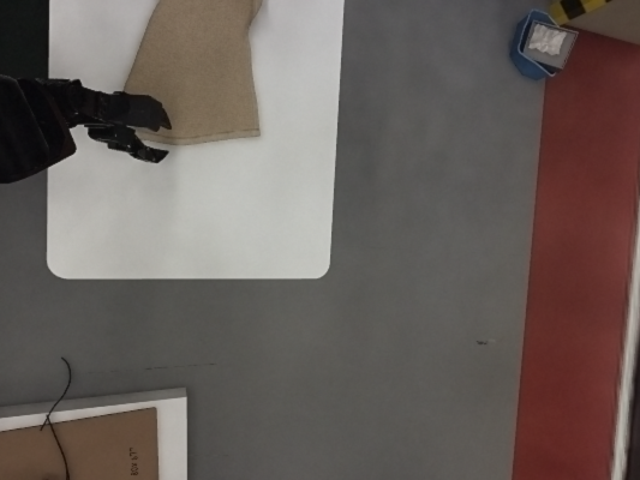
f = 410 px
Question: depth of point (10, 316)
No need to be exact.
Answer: It's about 1.4 m away.

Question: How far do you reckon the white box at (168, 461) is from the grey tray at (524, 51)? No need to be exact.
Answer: It comes to 2.5 m.

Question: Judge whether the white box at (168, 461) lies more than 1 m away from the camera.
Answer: yep

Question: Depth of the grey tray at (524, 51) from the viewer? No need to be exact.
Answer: 2.1 m from the camera.

